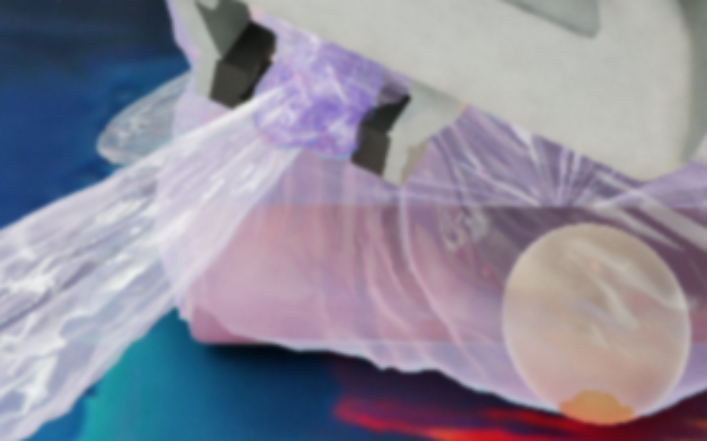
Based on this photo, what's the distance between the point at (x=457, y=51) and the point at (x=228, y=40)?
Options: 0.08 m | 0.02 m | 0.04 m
0.08 m
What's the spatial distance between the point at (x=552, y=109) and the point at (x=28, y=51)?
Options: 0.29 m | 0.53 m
0.29 m
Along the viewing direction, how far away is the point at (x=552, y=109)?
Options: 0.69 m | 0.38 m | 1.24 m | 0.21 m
1.24 m
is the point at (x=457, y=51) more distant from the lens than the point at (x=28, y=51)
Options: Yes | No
No
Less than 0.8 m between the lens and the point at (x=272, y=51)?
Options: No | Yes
No
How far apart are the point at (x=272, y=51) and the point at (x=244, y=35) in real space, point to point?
0.01 m
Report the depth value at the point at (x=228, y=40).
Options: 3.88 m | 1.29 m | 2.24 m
1.29 m
